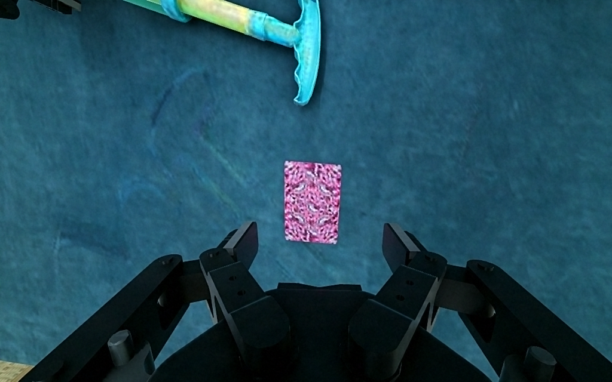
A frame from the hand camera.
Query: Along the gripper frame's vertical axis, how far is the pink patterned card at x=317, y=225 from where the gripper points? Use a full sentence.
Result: In the end effector's frame, the vertical correction needed to align with the pink patterned card at x=317, y=225 is 0.03 m down.
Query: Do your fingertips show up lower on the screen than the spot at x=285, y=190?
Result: Yes.
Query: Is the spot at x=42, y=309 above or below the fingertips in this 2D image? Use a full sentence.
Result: The spot at x=42, y=309 appears below the fingertips in the 2D image.
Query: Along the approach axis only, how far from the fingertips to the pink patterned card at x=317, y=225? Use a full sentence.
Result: The fingertips would come level with the pink patterned card after a forward move of 0.09 m.
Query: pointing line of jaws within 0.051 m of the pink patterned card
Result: Yes.
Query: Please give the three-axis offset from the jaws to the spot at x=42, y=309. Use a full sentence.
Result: The displacement from the fingertips to the spot at x=42, y=309 in the end-effector frame is 0.35 m left, 0.16 m down and 0.08 m forward.
